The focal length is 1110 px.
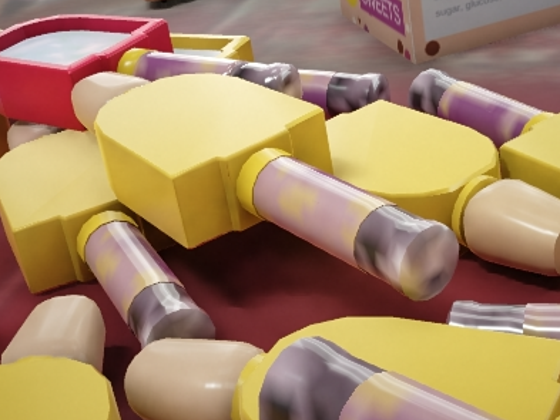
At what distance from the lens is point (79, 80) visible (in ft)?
1.40

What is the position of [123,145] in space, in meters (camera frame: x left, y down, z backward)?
(0.049, -0.020, -0.352)

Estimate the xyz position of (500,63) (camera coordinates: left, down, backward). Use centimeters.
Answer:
(-10.0, -6.6, -49.9)

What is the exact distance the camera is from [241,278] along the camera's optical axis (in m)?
0.37

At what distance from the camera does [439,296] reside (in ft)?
1.12

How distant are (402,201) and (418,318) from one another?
0.125 feet

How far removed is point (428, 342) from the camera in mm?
277

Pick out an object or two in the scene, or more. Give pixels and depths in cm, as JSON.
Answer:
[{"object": "yellow toy", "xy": [215, 177], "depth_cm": 33.5}]

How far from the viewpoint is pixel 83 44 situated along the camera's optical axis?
0.47 m

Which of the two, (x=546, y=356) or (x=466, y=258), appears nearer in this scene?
(x=546, y=356)

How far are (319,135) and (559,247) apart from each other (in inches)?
3.28

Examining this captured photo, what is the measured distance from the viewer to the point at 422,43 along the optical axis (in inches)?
20.09

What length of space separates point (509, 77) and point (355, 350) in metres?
0.24

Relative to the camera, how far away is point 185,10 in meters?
0.65

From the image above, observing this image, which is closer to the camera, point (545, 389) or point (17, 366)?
point (545, 389)

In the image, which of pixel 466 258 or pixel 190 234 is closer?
pixel 190 234

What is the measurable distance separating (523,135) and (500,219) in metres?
0.05

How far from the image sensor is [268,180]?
12.85 inches
